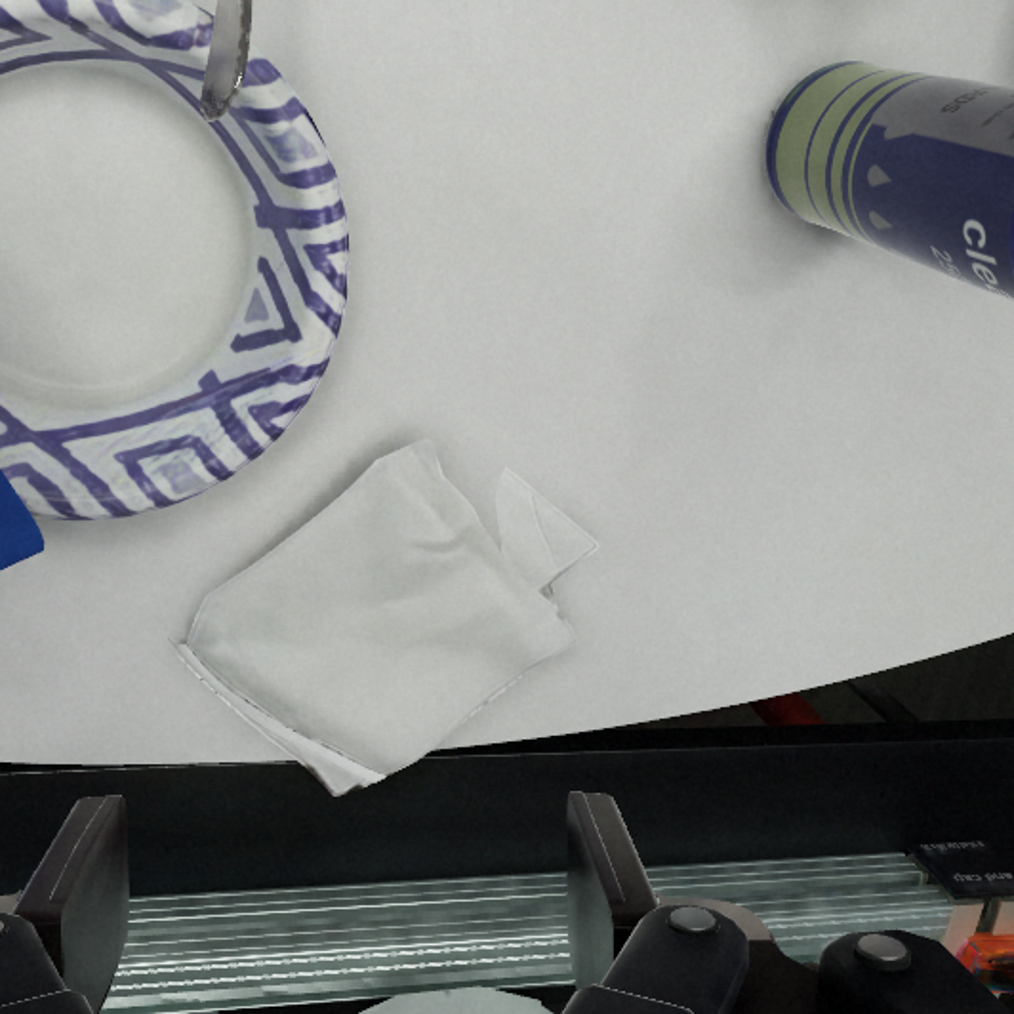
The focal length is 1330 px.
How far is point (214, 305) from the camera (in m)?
0.412
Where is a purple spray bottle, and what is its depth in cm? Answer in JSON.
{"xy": [986, 168], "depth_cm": 32.5}
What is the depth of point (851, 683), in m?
0.766
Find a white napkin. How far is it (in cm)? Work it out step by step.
Location: (380, 622)
Edges: (255, 727), (543, 497)
Apparent span = √((543 − 255)² + (727 − 497)²) = 369 px
Physical span ≈ 13.2 cm
Distance from the camera = focal length × physical span ÷ apparent span = 1330 × 13.2 ÷ 369 = 47.6 cm
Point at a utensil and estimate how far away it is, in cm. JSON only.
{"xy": [237, 37], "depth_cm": 28.6}
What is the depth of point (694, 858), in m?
0.547
